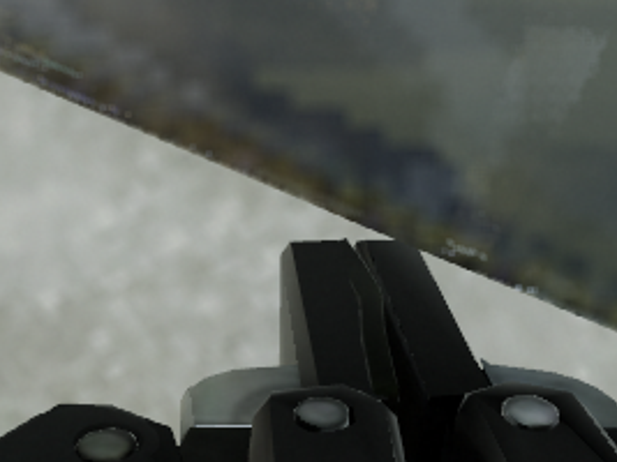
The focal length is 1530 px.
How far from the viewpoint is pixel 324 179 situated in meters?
0.116

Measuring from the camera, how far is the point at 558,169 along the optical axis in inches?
4.33

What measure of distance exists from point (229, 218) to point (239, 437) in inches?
36.05

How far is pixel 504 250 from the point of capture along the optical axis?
0.119 metres

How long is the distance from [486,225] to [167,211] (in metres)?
0.930

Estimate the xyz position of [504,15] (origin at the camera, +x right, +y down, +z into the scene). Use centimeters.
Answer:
(1.2, -1.4, 9.8)

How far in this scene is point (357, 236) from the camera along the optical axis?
1.065m

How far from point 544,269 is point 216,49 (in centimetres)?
3.3

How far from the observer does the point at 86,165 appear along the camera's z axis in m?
1.018

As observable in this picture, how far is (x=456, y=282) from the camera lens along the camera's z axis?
1.090 meters

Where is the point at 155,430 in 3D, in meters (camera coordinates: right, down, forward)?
(-0.012, 0.016, 0.123)

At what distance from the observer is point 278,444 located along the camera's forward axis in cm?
12.2

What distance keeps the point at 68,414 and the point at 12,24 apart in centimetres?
3.4

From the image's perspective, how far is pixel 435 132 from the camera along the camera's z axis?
10.9 centimetres

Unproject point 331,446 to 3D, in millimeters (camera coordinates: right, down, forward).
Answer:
(2, 17, 123)

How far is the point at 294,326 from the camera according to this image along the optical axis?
0.153 m
